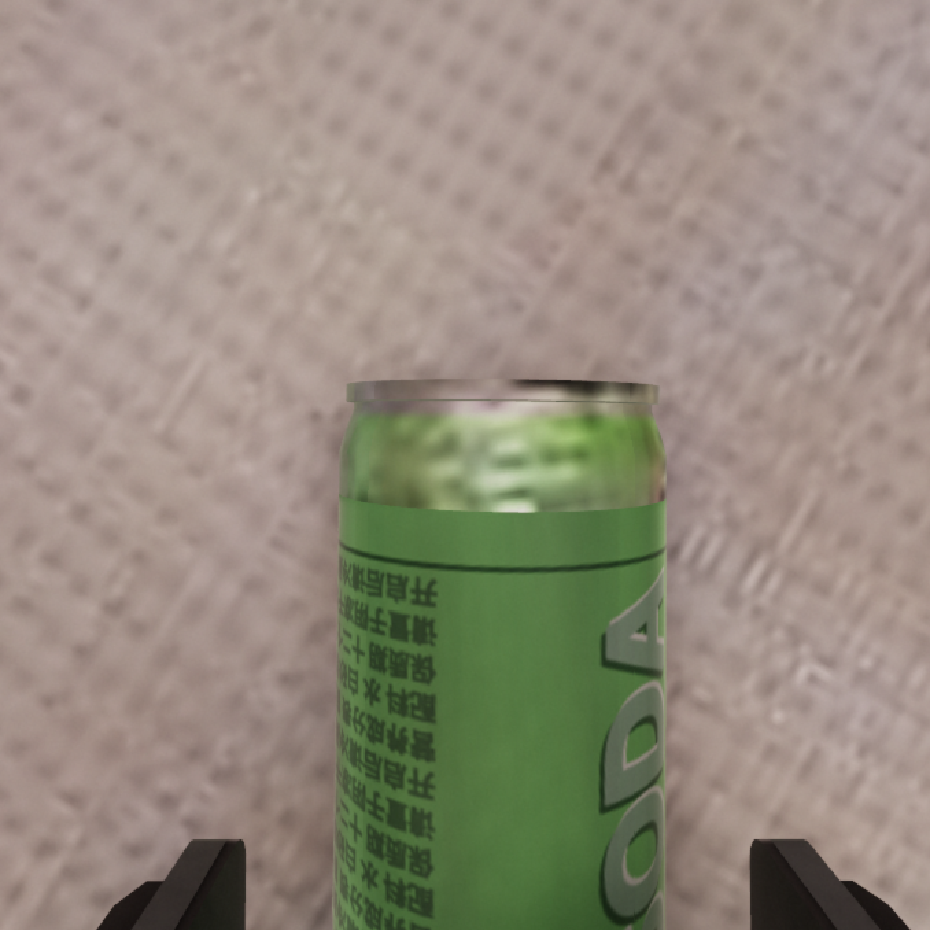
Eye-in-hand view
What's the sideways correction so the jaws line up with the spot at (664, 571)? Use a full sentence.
To line the gripper up with the spot at (664, 571), it needs to move 27 mm right.
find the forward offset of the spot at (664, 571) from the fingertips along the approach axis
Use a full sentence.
Along the gripper's pointing direction, the spot at (664, 571) lies ahead of the fingertips by 6 mm.
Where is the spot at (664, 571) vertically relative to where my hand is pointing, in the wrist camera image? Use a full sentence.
From the hand camera's perspective, the spot at (664, 571) is offset from the gripper centerline by 46 mm up.
